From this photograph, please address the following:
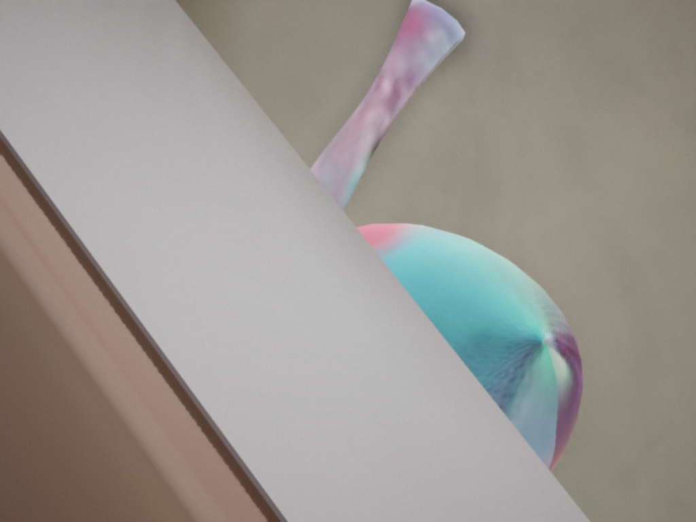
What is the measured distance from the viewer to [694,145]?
544 mm

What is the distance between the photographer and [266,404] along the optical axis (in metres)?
0.231

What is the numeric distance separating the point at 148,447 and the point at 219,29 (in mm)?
413

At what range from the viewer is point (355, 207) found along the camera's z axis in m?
0.598

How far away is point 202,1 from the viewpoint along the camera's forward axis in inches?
24.59

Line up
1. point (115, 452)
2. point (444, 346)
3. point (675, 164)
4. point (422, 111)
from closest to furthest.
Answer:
point (115, 452) → point (444, 346) → point (675, 164) → point (422, 111)

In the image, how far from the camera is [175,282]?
23.7cm

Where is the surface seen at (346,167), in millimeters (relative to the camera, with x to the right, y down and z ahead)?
(0, -22, 528)

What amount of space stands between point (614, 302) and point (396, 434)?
12.54 inches

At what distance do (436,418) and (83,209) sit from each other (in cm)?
4.9

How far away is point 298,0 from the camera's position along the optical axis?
60.7cm

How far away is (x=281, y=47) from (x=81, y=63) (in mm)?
352

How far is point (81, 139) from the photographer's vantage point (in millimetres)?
247

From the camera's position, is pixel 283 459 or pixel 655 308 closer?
pixel 283 459

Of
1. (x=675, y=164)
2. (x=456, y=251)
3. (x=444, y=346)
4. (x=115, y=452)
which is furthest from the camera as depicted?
(x=675, y=164)

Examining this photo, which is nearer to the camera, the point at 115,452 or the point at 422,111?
the point at 115,452

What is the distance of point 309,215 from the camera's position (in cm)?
27.1

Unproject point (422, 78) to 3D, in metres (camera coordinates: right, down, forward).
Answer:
(0.018, -0.045, 0.542)

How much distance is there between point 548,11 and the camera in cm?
56.6

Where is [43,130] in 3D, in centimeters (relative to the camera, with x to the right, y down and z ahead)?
(-3.3, -1.4, 24.3)

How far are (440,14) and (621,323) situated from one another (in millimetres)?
90

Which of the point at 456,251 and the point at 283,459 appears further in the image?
the point at 456,251
